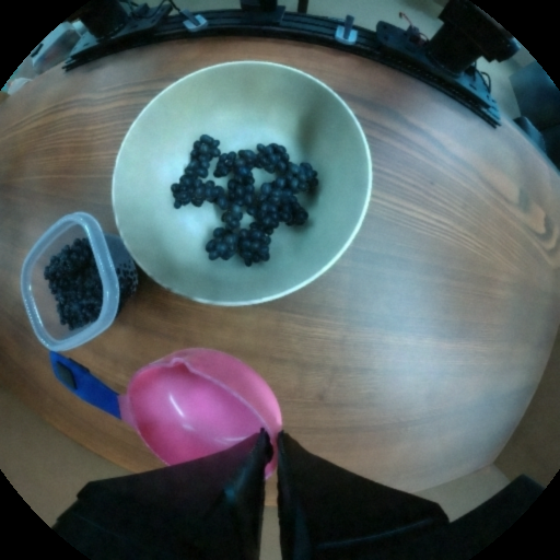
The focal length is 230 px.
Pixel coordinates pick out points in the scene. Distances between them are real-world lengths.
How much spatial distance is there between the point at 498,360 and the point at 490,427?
8.04 inches

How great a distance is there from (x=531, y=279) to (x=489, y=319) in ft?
0.496

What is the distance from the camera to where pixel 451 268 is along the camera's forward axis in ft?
0.780

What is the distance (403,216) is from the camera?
229 millimetres

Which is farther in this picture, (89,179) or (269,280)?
(89,179)

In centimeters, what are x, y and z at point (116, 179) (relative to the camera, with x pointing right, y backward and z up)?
(-11.0, -11.9, 6.7)

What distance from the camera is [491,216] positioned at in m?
0.230

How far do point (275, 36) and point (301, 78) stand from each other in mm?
204

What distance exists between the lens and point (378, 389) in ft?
0.836

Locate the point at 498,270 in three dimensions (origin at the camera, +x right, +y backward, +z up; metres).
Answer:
(0.328, -0.241, 0.014)

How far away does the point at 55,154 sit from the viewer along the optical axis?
0.201 m

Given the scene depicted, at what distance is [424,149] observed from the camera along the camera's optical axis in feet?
0.717

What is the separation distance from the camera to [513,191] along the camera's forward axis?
8.88 inches

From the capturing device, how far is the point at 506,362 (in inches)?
10.38

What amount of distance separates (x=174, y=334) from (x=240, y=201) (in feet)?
0.539

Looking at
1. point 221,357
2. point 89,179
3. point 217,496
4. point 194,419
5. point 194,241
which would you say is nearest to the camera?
point 217,496

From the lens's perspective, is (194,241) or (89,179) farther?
(89,179)
